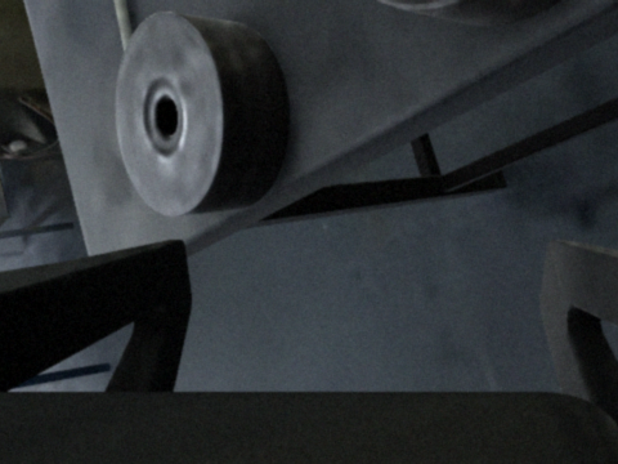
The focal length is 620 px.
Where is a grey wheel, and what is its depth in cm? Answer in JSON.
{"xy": [233, 121], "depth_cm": 27.7}
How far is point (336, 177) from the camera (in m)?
0.321
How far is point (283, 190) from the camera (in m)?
0.316
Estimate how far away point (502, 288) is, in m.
0.866
